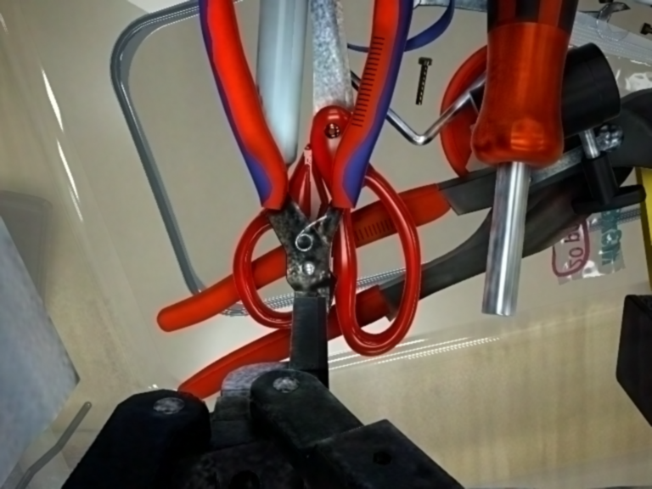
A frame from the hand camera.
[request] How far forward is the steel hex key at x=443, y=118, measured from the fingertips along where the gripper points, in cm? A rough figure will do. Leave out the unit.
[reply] 12
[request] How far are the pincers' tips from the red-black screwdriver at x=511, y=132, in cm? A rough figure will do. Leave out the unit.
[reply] 8
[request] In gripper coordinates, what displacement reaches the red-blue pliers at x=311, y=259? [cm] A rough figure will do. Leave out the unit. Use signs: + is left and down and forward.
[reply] [4, 2, 10]
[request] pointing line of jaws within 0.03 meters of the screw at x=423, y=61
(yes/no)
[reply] no
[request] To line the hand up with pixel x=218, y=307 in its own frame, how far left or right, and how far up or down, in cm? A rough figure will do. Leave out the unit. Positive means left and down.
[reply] [8, 5]
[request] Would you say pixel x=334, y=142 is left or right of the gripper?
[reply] left
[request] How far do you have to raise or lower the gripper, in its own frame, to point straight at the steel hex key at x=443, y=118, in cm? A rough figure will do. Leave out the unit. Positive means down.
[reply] -3
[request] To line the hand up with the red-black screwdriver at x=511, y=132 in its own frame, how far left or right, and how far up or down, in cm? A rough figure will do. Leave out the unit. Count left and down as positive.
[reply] [-2, -3]
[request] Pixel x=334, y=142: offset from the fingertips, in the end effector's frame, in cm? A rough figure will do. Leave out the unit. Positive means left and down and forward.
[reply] [3, -2, 11]
